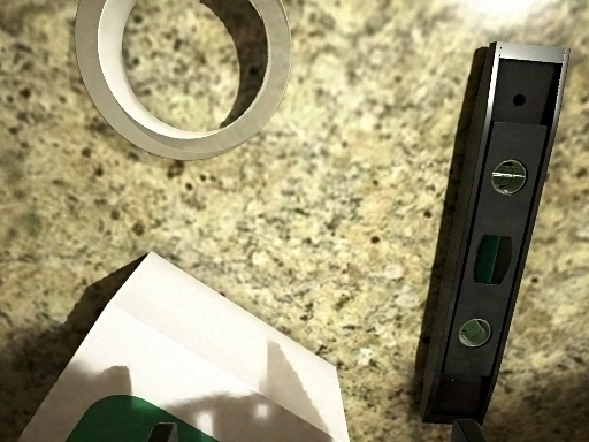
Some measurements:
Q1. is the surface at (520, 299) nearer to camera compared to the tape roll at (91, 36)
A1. no

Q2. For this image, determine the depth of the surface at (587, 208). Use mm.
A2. ~264 mm

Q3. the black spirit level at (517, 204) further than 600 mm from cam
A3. no

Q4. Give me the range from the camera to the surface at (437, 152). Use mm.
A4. ~253 mm

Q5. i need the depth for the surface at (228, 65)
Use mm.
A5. ~238 mm

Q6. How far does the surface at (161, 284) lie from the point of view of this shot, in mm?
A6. ~240 mm

